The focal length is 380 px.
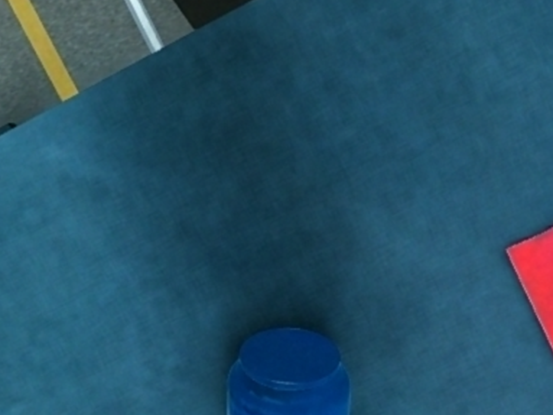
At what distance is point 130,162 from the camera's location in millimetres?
225

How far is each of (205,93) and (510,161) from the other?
0.187 metres

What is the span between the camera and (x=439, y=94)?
21.9 centimetres

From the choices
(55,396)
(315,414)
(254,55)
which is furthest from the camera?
(55,396)

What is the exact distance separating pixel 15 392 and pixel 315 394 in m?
0.196

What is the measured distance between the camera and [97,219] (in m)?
0.231

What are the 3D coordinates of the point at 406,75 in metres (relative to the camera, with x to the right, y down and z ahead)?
(0.076, -0.078, 0.217)

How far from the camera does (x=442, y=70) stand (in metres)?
0.217

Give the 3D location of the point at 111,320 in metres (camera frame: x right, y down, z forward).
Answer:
(-0.102, 0.069, 0.241)

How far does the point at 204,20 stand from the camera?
501mm

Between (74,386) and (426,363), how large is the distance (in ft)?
0.736

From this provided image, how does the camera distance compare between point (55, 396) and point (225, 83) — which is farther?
point (55, 396)

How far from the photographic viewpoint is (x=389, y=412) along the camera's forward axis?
0.830ft

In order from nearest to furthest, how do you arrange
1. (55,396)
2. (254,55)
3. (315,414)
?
(315,414) < (254,55) < (55,396)

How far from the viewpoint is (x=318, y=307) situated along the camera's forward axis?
24.1cm

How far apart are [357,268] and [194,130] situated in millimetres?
129

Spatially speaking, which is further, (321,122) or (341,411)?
(321,122)

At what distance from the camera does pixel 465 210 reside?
0.231m

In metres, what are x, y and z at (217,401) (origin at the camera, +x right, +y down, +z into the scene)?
(-0.038, 0.123, 0.251)

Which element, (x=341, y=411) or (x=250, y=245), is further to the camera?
(x=250, y=245)

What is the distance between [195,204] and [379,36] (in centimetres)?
14.6

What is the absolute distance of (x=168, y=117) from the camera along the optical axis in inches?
8.68

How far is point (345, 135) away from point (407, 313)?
0.118 m
